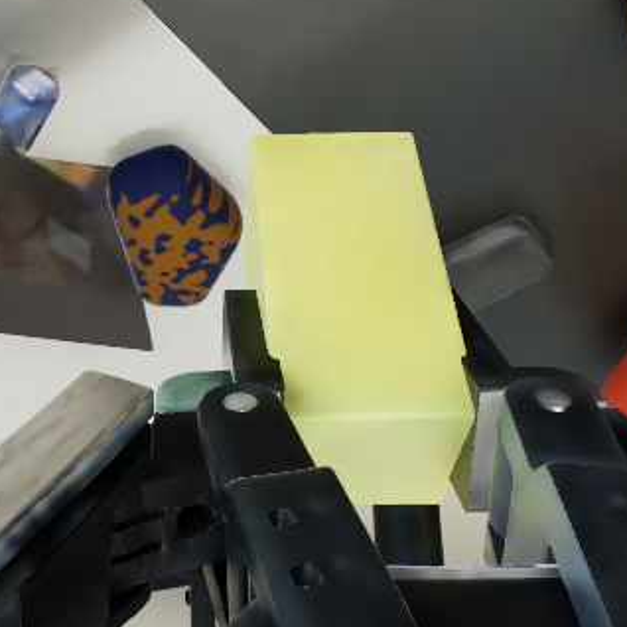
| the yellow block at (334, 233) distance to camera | 6.3 inches |
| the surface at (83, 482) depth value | 4.2 inches |
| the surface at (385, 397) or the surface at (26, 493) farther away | the surface at (385, 397) |
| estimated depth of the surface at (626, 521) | 4.1 inches |
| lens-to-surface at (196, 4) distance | 9.9 inches |
